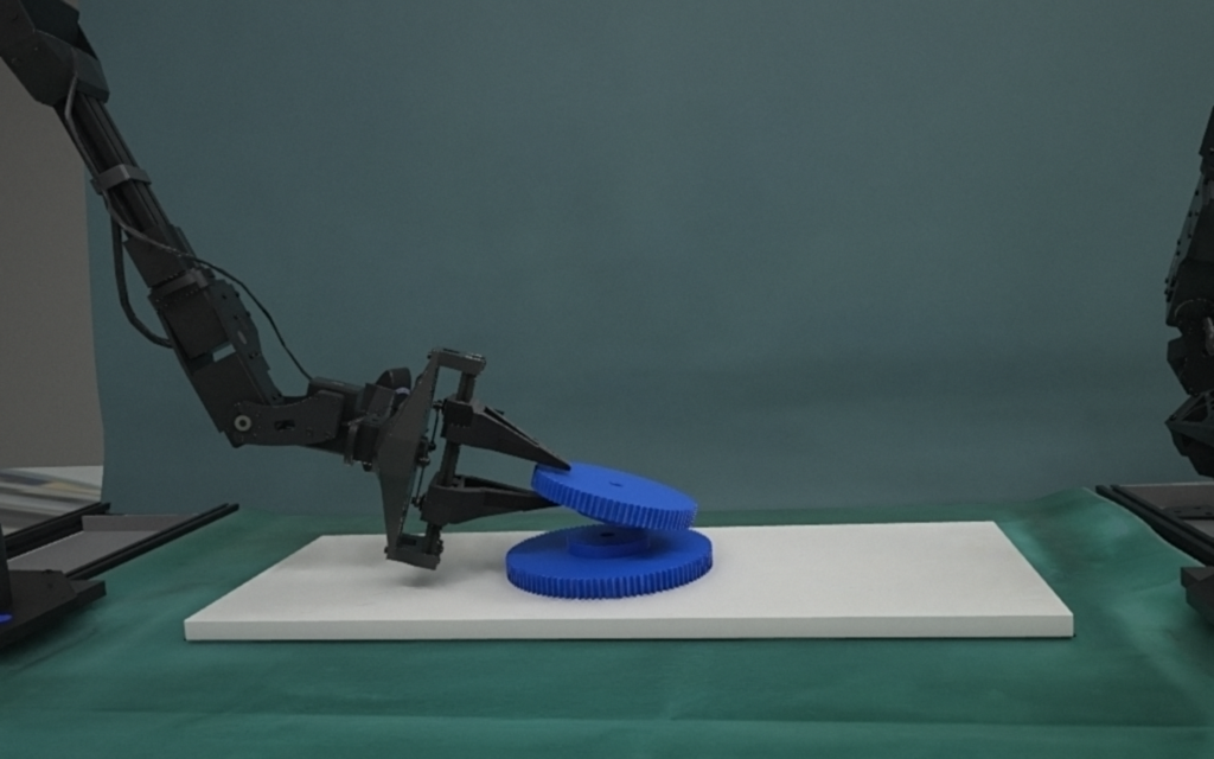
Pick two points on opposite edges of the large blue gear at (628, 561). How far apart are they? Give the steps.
Physical span ≈ 14.5 cm
Edge pixels: (506, 561), (712, 561)
Apparent span = 712 − 506 = 206 px
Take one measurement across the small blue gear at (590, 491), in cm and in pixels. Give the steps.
Physical span ≈ 11.7 cm
Edge pixels: (532, 477), (694, 517)
Apparent span = √((694 − 532)² + (517 − 477)²) = 167 px
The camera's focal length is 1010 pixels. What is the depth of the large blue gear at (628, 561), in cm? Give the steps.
Distance from the camera = focal length × physical span / apparent span = 1010 × 14.5 / 206 = 71.1 cm
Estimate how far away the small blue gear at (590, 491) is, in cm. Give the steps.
Distance from the camera = focal length × physical span / apparent span = 1010 × 11.7 / 167 = 70.8 cm
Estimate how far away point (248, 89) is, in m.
1.06
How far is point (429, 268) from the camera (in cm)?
101.0
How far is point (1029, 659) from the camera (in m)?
0.56
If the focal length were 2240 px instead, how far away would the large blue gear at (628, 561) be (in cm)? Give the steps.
Distance from the camera = focal length × physical span / apparent span = 2240 × 14.5 / 206 = 157.7 cm
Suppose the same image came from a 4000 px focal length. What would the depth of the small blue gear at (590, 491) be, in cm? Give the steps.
Distance from the camera = focal length × physical span / apparent span = 4000 × 11.7 / 167 = 280.2 cm
